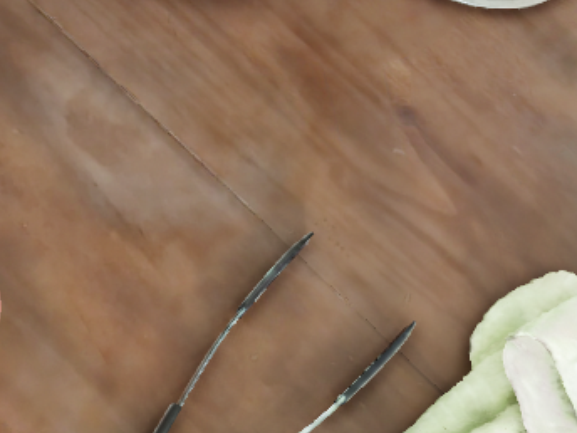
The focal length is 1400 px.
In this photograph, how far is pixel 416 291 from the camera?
90.3 cm

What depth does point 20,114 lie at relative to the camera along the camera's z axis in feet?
2.855

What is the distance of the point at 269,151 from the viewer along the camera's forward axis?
913 millimetres

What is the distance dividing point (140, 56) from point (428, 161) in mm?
206

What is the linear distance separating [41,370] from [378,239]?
0.238 metres

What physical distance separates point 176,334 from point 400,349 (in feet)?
0.472

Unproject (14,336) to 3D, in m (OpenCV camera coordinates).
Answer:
(-0.159, 0.069, 0.811)

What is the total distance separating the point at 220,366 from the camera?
841mm

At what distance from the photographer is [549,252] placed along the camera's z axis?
94.6 cm

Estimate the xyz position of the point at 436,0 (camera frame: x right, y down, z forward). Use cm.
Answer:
(10.7, -15.5, 100.6)

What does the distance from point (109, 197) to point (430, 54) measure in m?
0.262

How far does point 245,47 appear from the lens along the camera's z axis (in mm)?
941

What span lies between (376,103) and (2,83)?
0.823 ft

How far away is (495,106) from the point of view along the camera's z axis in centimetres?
98.3

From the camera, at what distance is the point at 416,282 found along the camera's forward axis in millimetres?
906

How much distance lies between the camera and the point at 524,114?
3.241 ft

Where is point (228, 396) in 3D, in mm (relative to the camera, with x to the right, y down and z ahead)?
(-36, 108, 835)
